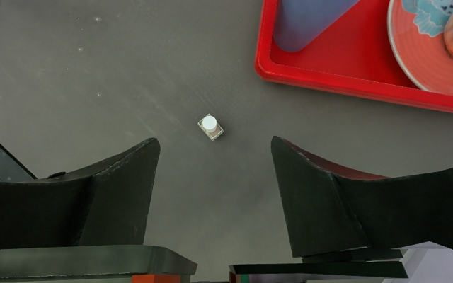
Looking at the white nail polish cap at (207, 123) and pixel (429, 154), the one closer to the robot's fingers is the white nail polish cap at (207, 123).
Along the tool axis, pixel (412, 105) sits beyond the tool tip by one hundred nine millimetres.
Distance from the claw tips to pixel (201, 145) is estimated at one hundred thirty-six millimetres.
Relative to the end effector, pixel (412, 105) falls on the right.
